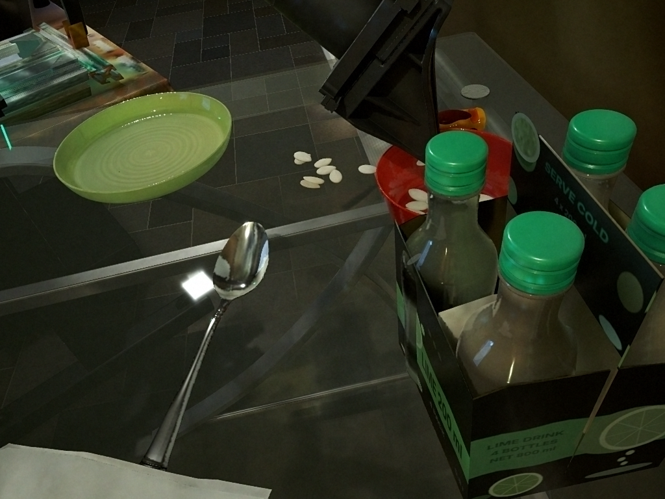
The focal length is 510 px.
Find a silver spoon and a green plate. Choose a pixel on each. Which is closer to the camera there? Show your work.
Silver spoon: pixel (243, 260), depth ≈ 40.9 cm
Green plate: pixel (180, 138), depth ≈ 56.1 cm
Comparison: 40.9 < 56.1
Closer: silver spoon
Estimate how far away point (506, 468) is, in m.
0.240
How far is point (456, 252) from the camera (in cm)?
23.7
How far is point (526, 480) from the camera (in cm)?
25.5
